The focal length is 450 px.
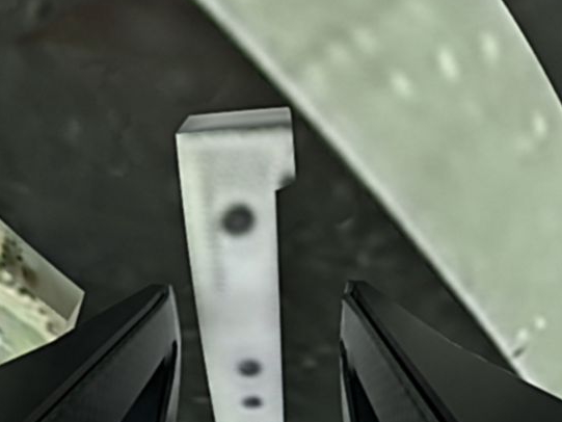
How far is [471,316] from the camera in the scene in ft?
0.295

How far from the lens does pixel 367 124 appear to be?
7.2 centimetres

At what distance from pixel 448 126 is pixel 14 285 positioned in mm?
96

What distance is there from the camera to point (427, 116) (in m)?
0.071

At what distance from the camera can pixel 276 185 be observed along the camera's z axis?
3.02 inches

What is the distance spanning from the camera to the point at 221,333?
9.1 centimetres

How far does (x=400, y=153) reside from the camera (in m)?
0.074

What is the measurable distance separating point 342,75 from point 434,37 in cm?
1.6

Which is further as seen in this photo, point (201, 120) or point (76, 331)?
point (201, 120)

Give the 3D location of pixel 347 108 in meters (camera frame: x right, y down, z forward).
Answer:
(0.011, -0.016, 0.070)

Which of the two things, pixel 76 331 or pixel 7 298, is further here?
pixel 7 298

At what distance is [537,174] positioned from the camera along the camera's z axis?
0.247ft

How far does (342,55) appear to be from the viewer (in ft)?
0.219

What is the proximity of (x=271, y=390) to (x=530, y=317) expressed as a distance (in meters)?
0.063

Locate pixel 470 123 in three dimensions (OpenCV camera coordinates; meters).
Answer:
(0.032, -0.015, 0.071)

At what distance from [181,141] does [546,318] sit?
0.090 m
